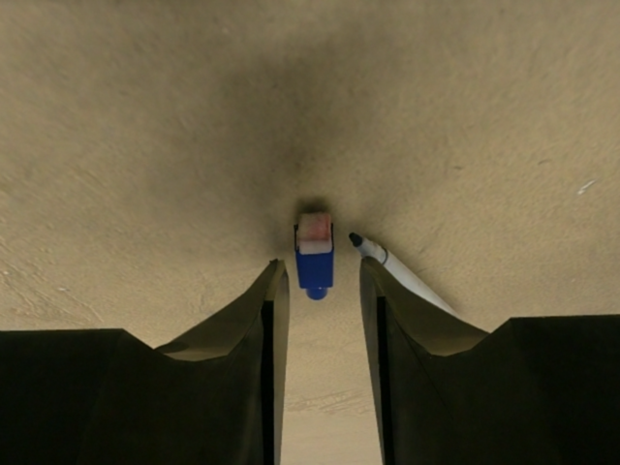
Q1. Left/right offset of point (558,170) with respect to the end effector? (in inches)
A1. 2.7 inches right

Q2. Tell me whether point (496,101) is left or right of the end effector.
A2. Right

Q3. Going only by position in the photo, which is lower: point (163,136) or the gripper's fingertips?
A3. The gripper's fingertips

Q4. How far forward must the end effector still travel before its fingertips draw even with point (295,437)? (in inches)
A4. 0.4 inches

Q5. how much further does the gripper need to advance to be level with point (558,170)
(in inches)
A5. 0.4 inches

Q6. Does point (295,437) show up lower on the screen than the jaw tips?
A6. Yes

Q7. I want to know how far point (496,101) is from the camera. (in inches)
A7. 4.3 inches

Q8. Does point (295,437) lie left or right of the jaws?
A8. Left

